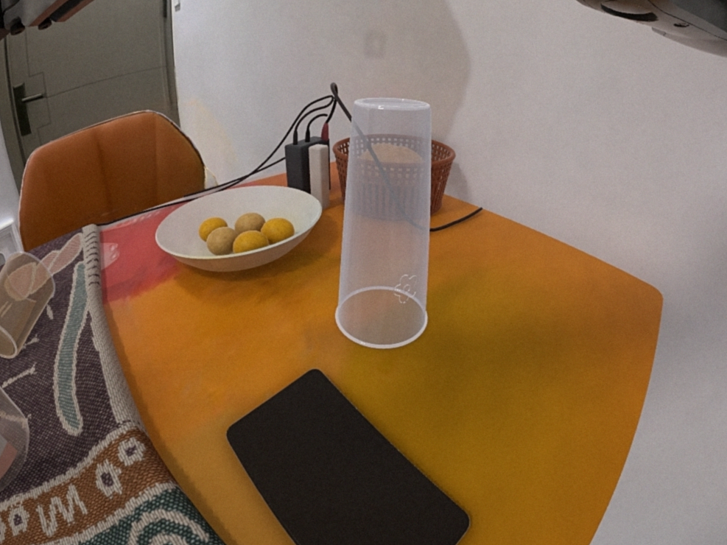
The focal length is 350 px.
distance the black phone at column 297, row 452 and the translucent brownish cup at column 9, row 331
Tell me briefly.
=> I get 28.3 cm.
camera to the white charger block at column 317, row 154 distance pls
Tell me briefly.
=> Roughly 43.4 cm.
At what distance from the camera does the translucent brownish cup at column 9, row 331 appear? Tell me briefly.
=> It's about 19.6 cm away.
Along the viewing direction, how far away is the frosted plastic cup at column 366, row 289? Tell me briefly.
=> Depth: 24.8 cm.
